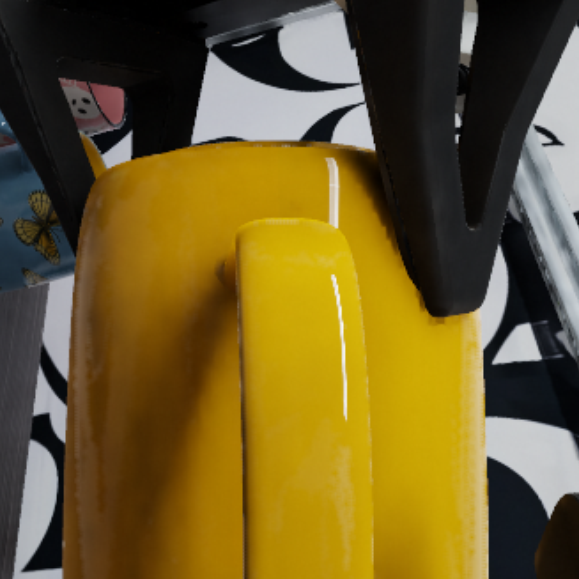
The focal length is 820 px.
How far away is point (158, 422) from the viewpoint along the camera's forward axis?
5.23 inches

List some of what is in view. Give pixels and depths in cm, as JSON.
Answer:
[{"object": "yellow mug", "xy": [305, 519], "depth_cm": 9.3}]

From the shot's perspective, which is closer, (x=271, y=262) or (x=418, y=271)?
(x=271, y=262)

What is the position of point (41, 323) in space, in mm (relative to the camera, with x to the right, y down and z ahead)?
(-200, 27, 645)

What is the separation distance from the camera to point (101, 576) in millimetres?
139

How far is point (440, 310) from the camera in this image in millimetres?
138

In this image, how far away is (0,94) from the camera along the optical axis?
0.583 ft

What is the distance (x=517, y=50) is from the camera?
0.148 metres

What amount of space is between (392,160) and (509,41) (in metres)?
0.040

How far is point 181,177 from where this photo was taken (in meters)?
0.136

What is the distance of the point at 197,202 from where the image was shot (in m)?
0.134

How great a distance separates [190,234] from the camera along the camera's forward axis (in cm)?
13.3

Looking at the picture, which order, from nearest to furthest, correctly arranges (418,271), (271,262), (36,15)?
(271,262) → (418,271) → (36,15)

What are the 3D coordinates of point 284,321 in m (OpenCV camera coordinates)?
(-0.001, 0.003, 0.096)

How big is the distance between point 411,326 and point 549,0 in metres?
0.064

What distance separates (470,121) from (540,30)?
0.065ft

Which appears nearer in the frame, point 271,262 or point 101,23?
point 271,262

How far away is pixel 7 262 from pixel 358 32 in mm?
377
